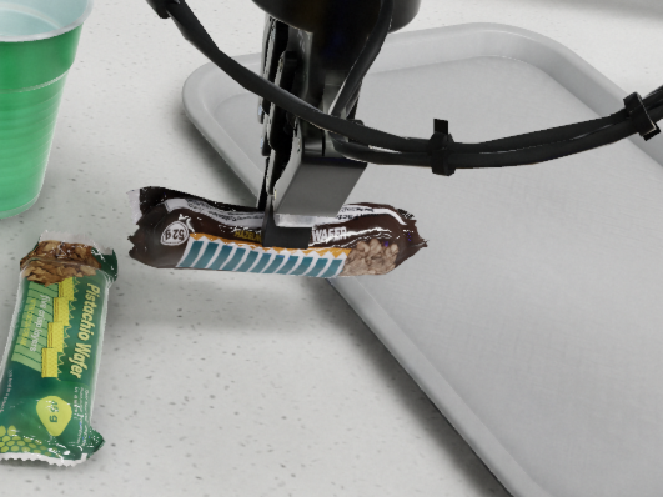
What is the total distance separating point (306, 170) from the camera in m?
0.514

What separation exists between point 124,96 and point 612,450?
363 millimetres

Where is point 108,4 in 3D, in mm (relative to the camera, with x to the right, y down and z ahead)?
(-152, -166, 888)

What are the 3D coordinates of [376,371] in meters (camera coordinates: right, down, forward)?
(0.022, 0.060, 0.647)

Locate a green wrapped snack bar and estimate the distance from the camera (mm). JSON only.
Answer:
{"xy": [34, 403], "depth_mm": 554}

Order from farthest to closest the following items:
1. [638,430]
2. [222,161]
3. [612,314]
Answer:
[222,161] → [612,314] → [638,430]

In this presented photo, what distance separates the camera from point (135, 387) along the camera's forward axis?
605 millimetres

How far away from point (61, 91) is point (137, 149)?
10.6 cm

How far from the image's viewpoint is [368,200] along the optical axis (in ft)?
2.485

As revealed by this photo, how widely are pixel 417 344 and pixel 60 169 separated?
22.4cm

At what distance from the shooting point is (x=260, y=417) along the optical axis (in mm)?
606

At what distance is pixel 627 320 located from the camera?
0.715m

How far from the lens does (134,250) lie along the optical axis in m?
0.593

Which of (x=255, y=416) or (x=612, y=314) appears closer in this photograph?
(x=255, y=416)

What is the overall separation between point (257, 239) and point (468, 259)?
0.174m

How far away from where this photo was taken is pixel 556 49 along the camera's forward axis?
0.922m

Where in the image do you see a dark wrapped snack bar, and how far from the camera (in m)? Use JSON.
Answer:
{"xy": [171, 244], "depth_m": 0.585}

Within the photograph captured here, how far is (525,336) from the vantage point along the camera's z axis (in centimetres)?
68.7

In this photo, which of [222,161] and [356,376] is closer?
[356,376]

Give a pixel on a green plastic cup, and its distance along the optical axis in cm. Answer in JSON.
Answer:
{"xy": [13, 44], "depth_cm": 60.3}
